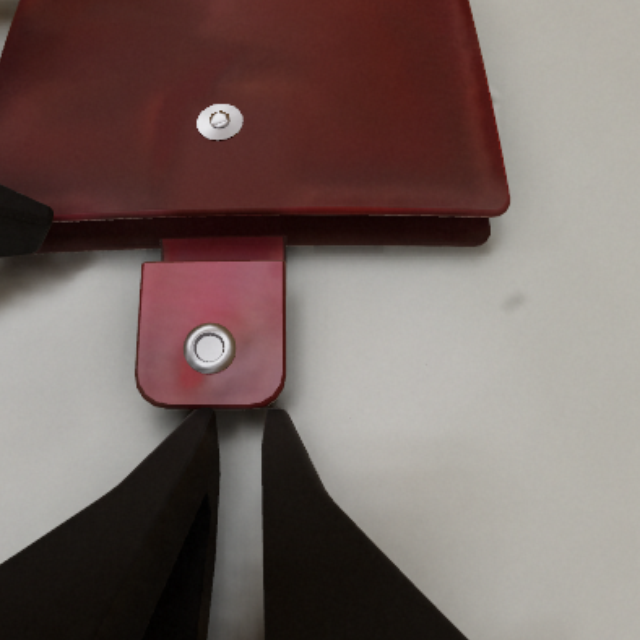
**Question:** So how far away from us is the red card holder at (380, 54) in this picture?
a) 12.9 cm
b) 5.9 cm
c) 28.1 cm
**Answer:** a

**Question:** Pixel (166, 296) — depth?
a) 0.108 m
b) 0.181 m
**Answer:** a

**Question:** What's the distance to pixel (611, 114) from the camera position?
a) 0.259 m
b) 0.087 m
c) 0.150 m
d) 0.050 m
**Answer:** c

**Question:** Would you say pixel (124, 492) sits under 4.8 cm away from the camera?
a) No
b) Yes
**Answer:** a

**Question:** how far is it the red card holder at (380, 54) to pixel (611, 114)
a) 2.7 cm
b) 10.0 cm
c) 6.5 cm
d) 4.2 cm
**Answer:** c

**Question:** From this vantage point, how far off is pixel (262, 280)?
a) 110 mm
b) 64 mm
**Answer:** a

